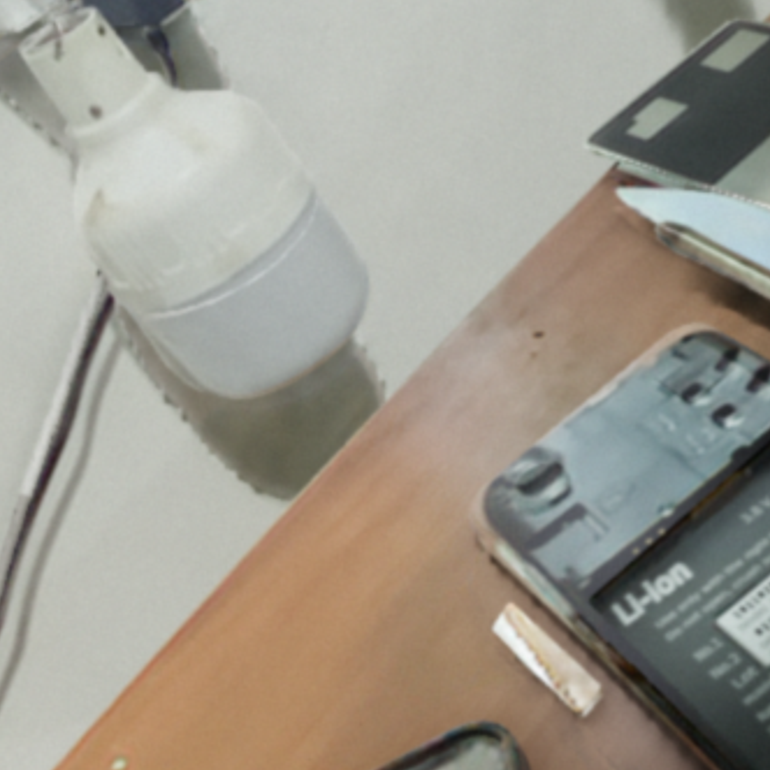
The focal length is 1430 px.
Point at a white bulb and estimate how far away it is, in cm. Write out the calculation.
Position in the image: (156, 200)
Edge pixels: (76, 230), (259, 109)
Apparent span = sqrt((259 - 76)^2 + (230 - 109)^2) = 219 px
True span: about 6.6 cm
Depth = focal length * true span / apparent span = 1430 * 6.6 / 219 = 43.1 cm
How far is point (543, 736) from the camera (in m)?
0.231
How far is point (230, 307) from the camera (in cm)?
43.8
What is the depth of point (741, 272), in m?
0.288
